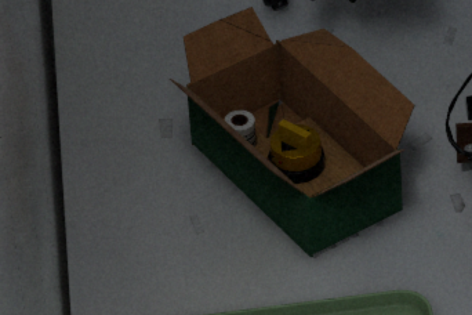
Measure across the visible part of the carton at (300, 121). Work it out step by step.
True span ≈ 30.4 cm
Edges: (202, 27), (395, 213)
Span in the image = √((395 − 202)² + (213 − 27)²) = 268 px
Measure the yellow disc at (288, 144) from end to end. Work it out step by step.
True span ≈ 5.8 cm
Edges: (270, 140), (321, 154)
Span in the image = √((321 − 270)² + (154 − 140)²) = 53 px
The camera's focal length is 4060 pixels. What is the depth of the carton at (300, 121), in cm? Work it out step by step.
Distance from the camera = focal length × true span ÷ span in the image = 4060 × 30.4 ÷ 268 = 460.5 cm
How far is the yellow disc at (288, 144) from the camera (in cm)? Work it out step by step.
Distance from the camera = focal length × true span ÷ span in the image = 4060 × 5.8 ÷ 53 = 444.3 cm
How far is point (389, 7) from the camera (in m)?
4.737
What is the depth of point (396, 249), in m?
4.431
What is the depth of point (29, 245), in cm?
356.2
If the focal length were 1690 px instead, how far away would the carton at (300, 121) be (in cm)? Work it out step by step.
Distance from the camera = focal length × true span ÷ span in the image = 1690 × 30.4 ÷ 268 = 191.7 cm
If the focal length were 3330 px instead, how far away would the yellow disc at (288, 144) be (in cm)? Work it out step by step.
Distance from the camera = focal length × true span ÷ span in the image = 3330 × 5.8 ÷ 53 = 364.4 cm
